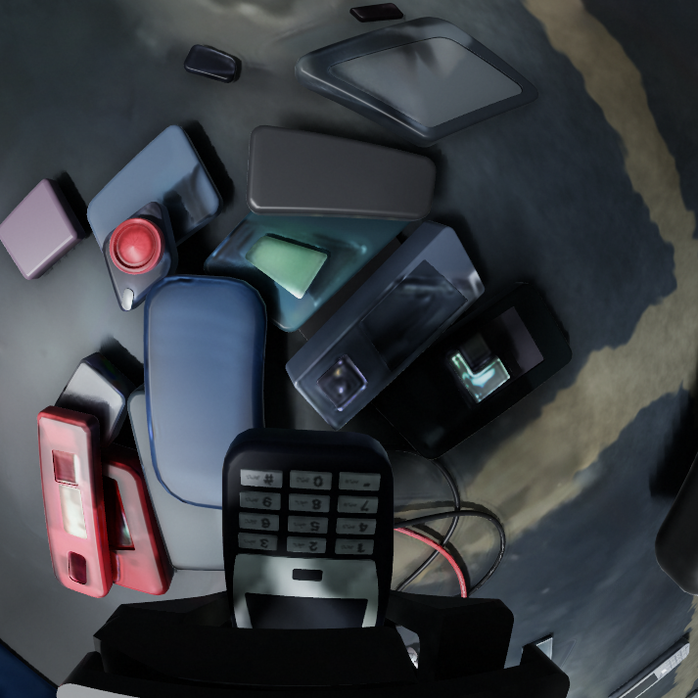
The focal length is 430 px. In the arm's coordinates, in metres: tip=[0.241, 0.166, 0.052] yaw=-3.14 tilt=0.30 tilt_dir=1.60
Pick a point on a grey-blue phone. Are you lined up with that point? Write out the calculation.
Grey-blue phone: at (353, 338)
Going straight down, the gripper lands at: (301, 499)
Offset right in the image ~ 0.022 m
Offset up in the image ~ 0.099 m
Image right, in the arm's axes = (cos(yaw), sin(yaw)) = (cos(-3.14), sin(-3.14)) = (-1.000, -0.002)
Image up, in the arm's axes = (-sin(yaw), cos(yaw)) = (0.002, -1.000)
Move = offset right * image right + offset up * image up = 0.022 * (-1.000, -0.002) + 0.099 * (0.002, -1.000) = (-0.022, -0.099) m
New position = tip + move = (0.241, 0.166) + (-0.022, -0.099) = (0.219, 0.067) m
Length of the move = sqrt((-0.022)**2 + (-0.099)**2) = 0.101 m
Lined up (within 0.02 m)? 0.101 >= 0.02, so no
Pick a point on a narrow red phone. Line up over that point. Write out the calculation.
Narrow red phone: at (77, 560)
Going straight down, the gripper lands at: (301, 499)
Offset right in the image ~ -0.130 m
Offset up in the image ~ -0.028 m
Image right, in the arm's axes = (cos(yaw), sin(yaw)) = (cos(-3.14), sin(-3.14)) = (-1.000, -0.002)
Image up, in the arm's axes = (-sin(yaw), cos(yaw)) = (0.002, -1.000)
Move = offset right * image right + offset up * image up = -0.130 * (-1.000, -0.002) + (-0.028) * (0.002, -1.000) = (0.130, 0.028) m
New position = tip + move = (0.241, 0.166) + (0.130, 0.028) = (0.371, 0.194) m
Length of the move = sqrt(0.130**2 + 0.028**2) = 0.133 m
Lined up before moving (within 0.02 m)? 0.133 >= 0.02, so no
